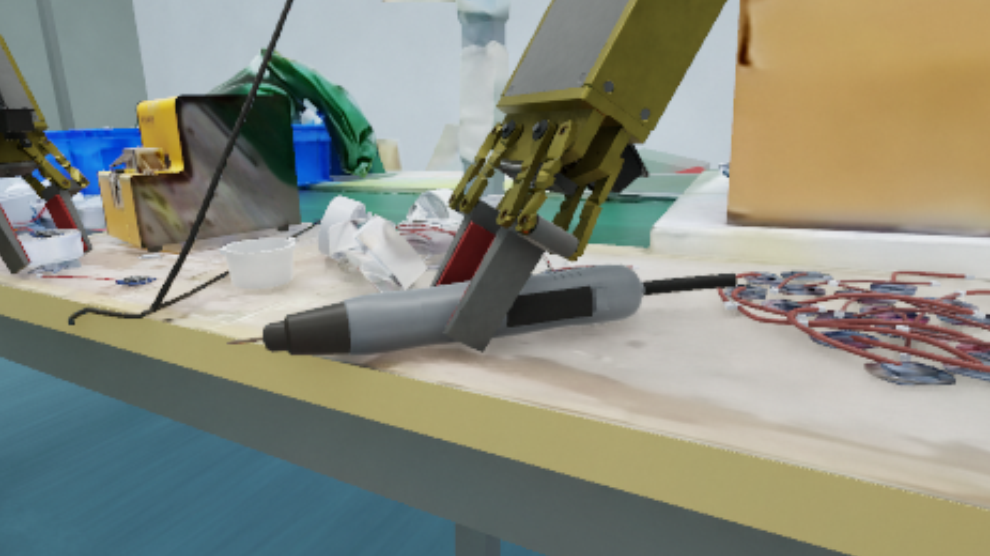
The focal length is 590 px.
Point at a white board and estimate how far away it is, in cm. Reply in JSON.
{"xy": [702, 236], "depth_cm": 48.3}
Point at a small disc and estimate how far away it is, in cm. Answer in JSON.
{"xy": [845, 336], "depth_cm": 29.5}
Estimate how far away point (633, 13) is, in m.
0.251
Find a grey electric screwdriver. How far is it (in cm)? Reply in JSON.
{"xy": [366, 332], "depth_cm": 28.8}
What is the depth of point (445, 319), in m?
0.298
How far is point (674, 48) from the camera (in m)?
0.261
